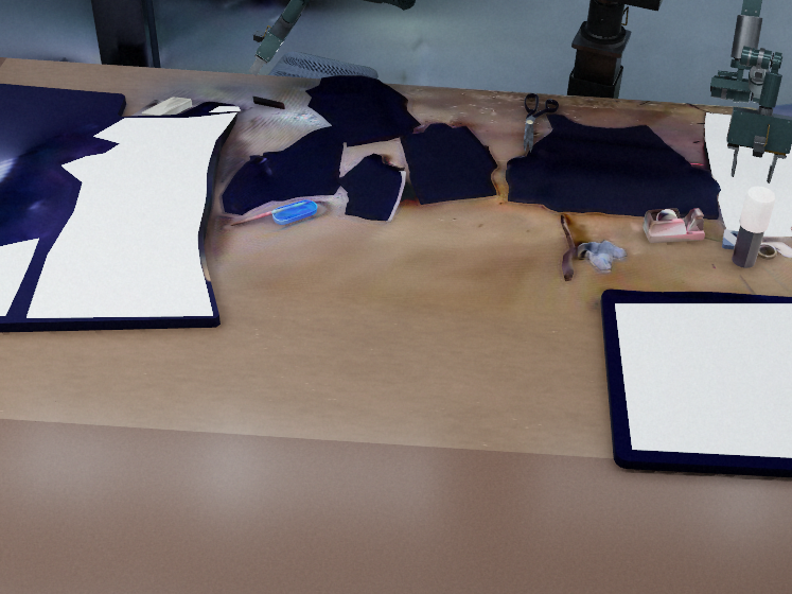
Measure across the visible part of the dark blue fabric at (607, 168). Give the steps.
Real size: about 53.9 cm
Endpoints: (515, 157), (718, 183)
Size in the image = sqrt((718 - 515)^2 + (183 - 157)^2) = 205 px
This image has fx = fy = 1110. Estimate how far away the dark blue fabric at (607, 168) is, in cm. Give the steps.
Distance from the camera = focal length * real size / size in the image = 1110 * 53.9 / 205 = 291.8 cm
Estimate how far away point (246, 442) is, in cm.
216.3
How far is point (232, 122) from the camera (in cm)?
299.4
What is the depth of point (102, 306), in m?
2.39
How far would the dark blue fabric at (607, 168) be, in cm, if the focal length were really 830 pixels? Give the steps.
Distance from the camera = focal length * real size / size in the image = 830 * 53.9 / 205 = 218.2 cm
